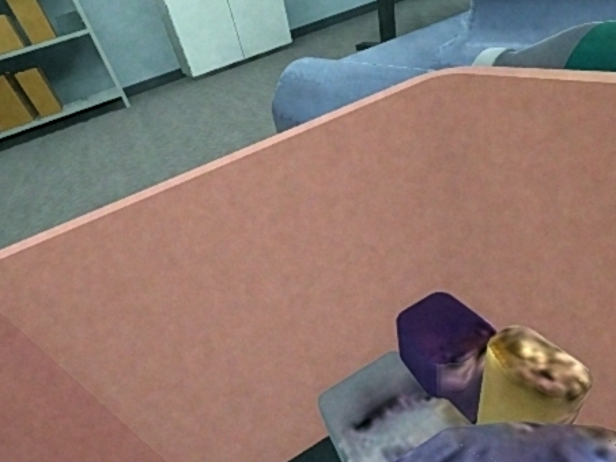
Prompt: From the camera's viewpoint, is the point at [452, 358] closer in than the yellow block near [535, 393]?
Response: no

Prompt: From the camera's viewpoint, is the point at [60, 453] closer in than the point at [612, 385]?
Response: yes

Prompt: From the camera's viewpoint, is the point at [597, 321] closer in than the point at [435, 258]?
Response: yes

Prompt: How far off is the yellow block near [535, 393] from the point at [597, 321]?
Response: ~0.052 m

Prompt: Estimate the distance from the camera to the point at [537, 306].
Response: ~0.213 m

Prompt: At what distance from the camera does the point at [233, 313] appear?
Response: ~0.198 m

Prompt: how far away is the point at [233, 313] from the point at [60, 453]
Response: ~0.095 m

